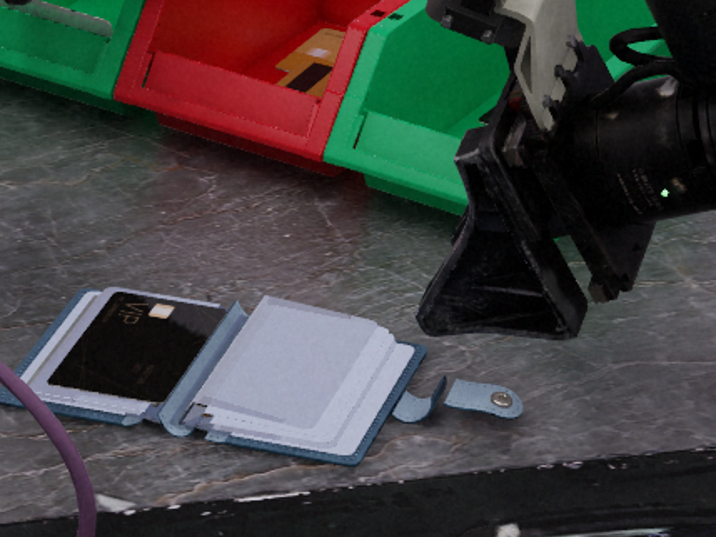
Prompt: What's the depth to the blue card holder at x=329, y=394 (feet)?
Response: 5.2

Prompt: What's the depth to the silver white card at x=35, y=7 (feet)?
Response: 6.0

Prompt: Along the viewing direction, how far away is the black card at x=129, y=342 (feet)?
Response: 5.3

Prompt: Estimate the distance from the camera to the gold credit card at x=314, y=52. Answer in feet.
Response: 6.2

